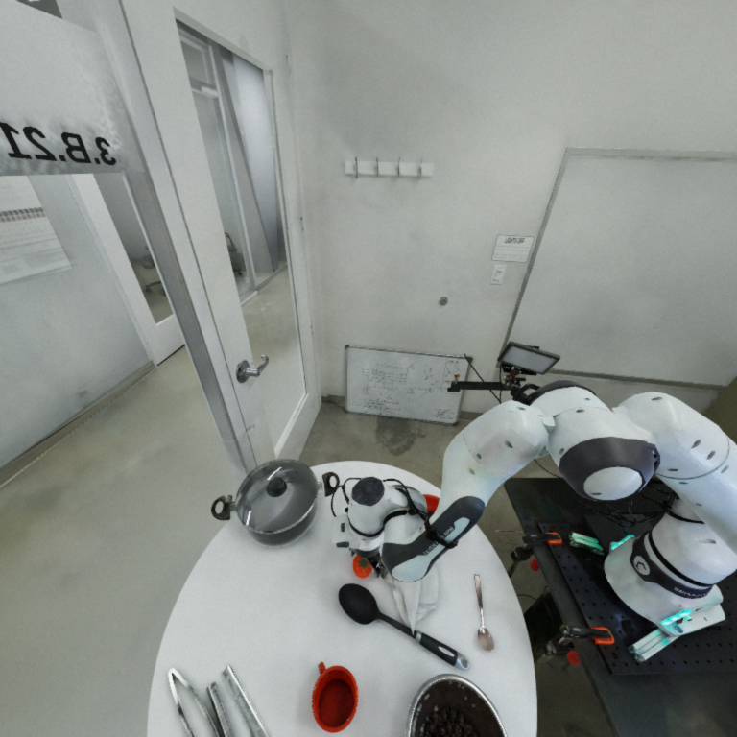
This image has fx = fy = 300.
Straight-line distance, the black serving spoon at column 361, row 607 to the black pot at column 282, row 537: 277 mm.
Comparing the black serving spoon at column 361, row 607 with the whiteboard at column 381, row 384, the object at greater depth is the whiteboard.
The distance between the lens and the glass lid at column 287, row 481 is 933 mm.
